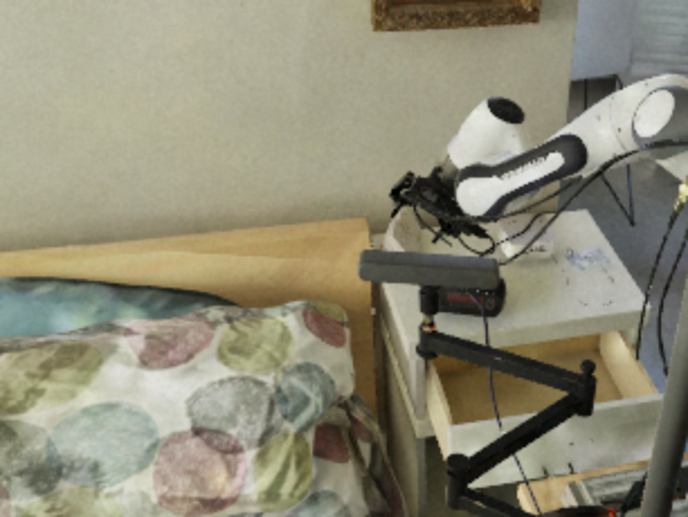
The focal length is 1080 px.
In this image, is the spot at (x=430, y=488) over 5 m away from the camera? Yes or no?
no
In this image, is the spot at (x=549, y=358) over 3 m away from the camera? Yes or no?
no
In this image, is the spot at (x=590, y=160) over 3 m away from the camera? Yes or no?
no
In this image, is the spot at (x=221, y=425) over 0.9 m away from the camera? Yes or no?
yes
In this image, is the spot at (x=172, y=414) over 1 m away from the camera? Yes or no?
yes
